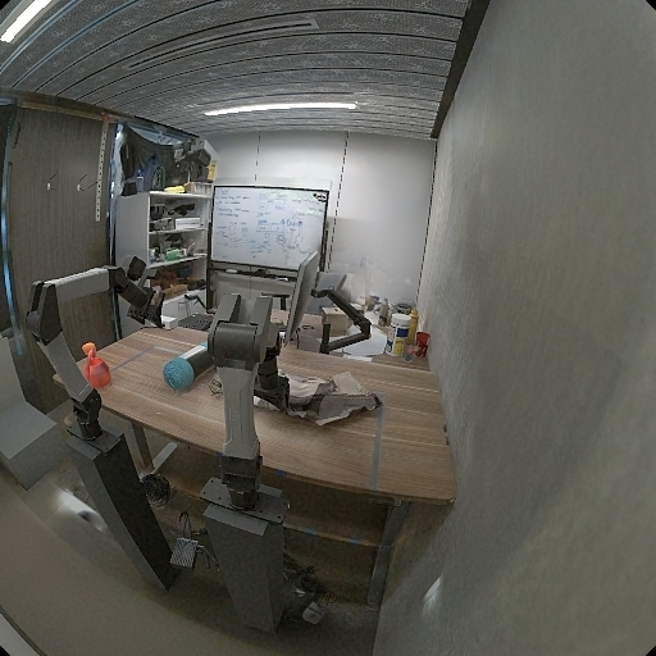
From the viewpoint, the white wipes canister seen at (395, 349) is farther than the scarf seen at (310, 401) by approximately 70.7 cm.
Between the red watering can seen at (94, 374) and the white wipes canister seen at (395, 349), the distance is 138.8 cm.
The z-distance from the camera to the spot at (518, 89) is 53.2 cm.
The distance from the scarf seen at (310, 401) to the teal yarn seen at (174, 368) is 47.6 cm.
The z-distance from the camera to the spot at (369, 411) is 101.4 cm.
Of the spot at (590, 496) and the teal yarn seen at (174, 368), the one in front from the camera's view is the spot at (590, 496).
